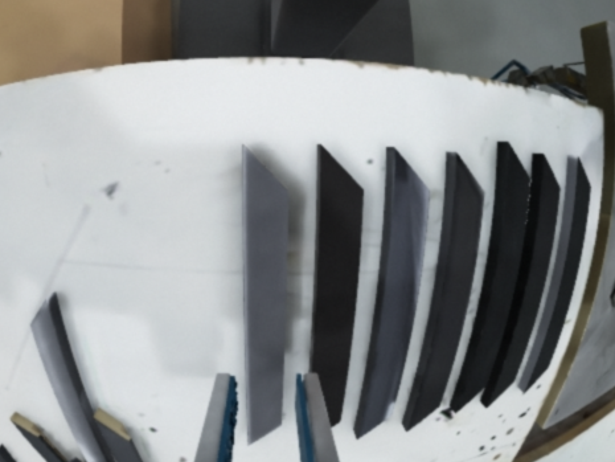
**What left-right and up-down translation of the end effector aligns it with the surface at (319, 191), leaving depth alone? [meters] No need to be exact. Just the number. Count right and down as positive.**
(+0.02, -0.09)

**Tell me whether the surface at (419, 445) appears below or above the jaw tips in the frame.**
below

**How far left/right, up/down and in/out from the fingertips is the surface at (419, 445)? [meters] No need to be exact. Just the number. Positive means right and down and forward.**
(+0.11, +0.10, +0.03)

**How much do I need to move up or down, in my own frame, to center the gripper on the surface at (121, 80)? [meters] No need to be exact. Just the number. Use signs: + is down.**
-0.14

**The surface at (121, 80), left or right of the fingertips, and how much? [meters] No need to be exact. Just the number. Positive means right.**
-0.07

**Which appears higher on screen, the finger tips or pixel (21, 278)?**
pixel (21, 278)

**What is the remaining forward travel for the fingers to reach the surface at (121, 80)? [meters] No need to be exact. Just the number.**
0.03

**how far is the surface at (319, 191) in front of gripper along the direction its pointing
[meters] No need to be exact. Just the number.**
0.02

